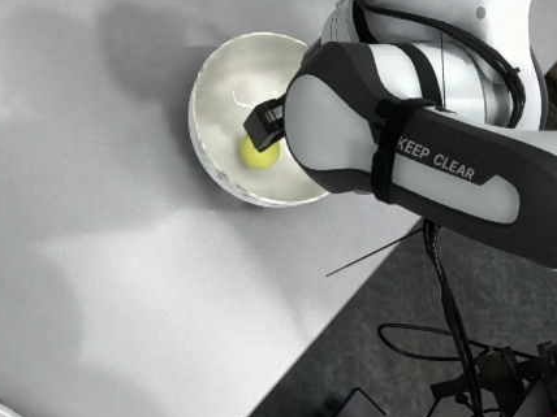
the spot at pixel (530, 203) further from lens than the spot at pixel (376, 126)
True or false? false
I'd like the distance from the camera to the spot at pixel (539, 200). 21.6 inches
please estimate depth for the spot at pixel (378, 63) 26.7 inches
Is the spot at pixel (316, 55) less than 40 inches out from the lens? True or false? true
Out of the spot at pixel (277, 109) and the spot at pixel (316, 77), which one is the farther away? the spot at pixel (277, 109)
